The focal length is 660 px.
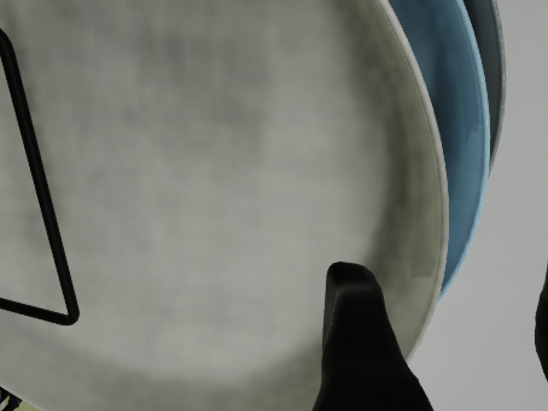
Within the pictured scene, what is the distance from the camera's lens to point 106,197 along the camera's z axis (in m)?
0.18

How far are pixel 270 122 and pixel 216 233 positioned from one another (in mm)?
37

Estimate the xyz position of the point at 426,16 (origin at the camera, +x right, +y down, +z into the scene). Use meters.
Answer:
(0.034, -0.043, 0.149)

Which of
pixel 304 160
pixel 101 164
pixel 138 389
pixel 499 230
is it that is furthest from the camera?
pixel 499 230

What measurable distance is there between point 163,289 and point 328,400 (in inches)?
4.87

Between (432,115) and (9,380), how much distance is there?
0.17 m

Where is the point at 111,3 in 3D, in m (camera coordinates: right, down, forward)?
(-0.036, -0.045, 0.144)

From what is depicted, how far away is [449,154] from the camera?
0.537ft

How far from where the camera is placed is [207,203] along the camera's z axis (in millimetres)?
165

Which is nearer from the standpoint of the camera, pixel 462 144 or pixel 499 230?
pixel 462 144

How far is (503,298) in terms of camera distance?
0.35 metres

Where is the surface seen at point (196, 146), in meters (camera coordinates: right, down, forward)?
(-0.019, -0.014, 0.157)

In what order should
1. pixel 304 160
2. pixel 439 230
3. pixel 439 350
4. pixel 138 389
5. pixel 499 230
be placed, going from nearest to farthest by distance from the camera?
pixel 439 230
pixel 304 160
pixel 138 389
pixel 499 230
pixel 439 350

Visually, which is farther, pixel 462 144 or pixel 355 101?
pixel 462 144

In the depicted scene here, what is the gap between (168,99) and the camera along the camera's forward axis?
153 millimetres

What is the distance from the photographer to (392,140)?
0.455 ft

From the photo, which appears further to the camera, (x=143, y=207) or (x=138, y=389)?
(x=138, y=389)

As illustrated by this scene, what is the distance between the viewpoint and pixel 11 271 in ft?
0.69

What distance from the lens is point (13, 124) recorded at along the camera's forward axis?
174mm

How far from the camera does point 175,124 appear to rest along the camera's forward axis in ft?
0.51

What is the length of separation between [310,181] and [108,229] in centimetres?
6.5

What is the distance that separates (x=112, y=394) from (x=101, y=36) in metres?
0.12

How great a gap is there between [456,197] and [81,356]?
5.21 inches
